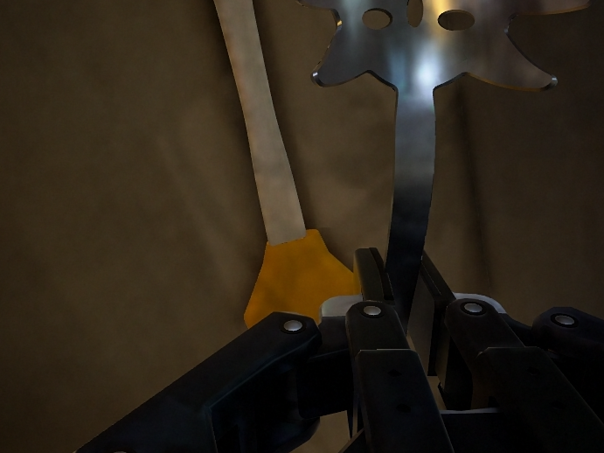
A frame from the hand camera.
What's the distance from my viewpoint to the spatula near (287, 264), in cm? Round it.

27 cm

How far off is point (435, 3) from whoever took this picture, in cm? Round it.

14 cm

Looking at this photo, what's the depth of point (12, 415), in cm? Round it.

30 cm

Out of point (125, 216) and point (584, 135), which one is the farther away?

point (125, 216)

Please report the distance between the lens and point (214, 335). (Unit: cm) Round it.

30 cm

Say the depth of point (82, 294). (Unit: cm) Round it.

27 cm

What is the direct line distance between the spatula near (287, 264) and point (12, 415), in cm? Round it.

17 cm

